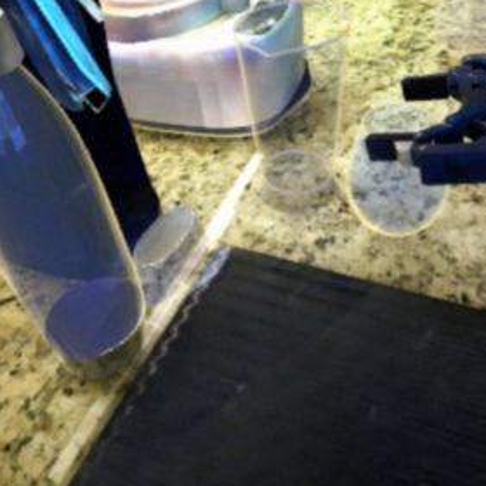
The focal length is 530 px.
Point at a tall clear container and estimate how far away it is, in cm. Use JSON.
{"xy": [287, 82], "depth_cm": 42.7}
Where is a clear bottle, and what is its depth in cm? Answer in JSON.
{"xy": [40, 197], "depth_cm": 29.6}
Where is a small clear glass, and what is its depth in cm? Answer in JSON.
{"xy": [478, 19], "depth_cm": 66.0}
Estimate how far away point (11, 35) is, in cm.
26.8
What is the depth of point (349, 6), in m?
0.874
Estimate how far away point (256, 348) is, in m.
0.397
